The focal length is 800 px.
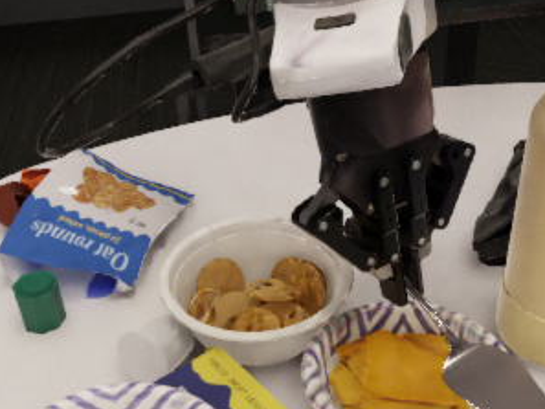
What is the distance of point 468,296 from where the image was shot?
69.6cm

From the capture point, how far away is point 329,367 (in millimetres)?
605

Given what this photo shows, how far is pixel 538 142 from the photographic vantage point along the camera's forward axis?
1.773 feet

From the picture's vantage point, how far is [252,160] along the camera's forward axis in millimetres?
900

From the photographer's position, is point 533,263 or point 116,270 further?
point 116,270

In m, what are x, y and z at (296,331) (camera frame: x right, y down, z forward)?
(0.017, 0.092, 0.581)

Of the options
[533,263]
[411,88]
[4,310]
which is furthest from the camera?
[4,310]

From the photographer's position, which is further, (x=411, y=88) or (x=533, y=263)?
(x=533, y=263)

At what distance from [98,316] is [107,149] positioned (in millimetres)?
296

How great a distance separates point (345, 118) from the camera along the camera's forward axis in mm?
460

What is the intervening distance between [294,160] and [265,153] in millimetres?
38

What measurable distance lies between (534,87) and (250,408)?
64.1cm

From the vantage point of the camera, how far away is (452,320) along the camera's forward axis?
62.0cm

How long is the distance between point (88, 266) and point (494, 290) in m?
0.355

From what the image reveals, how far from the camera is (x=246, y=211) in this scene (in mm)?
817

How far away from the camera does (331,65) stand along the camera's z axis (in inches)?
15.37

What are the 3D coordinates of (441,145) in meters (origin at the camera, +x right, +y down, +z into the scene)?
(0.108, -0.037, 0.524)
